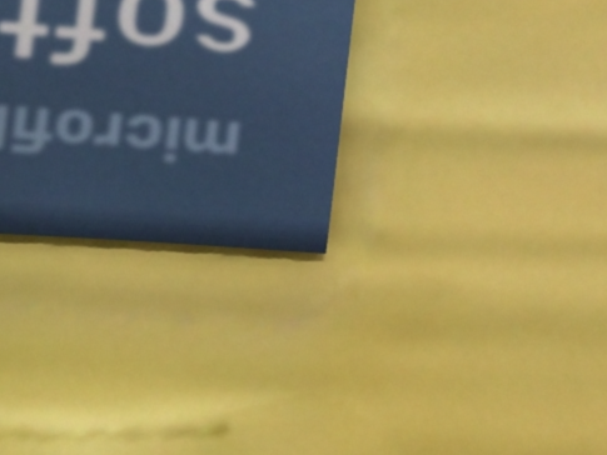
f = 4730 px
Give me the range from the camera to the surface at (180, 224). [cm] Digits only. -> 54.1
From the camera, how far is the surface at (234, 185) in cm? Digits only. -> 54.3
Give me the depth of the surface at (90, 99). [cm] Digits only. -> 54.7
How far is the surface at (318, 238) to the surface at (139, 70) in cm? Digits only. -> 2.9
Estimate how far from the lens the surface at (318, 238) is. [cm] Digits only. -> 54.2
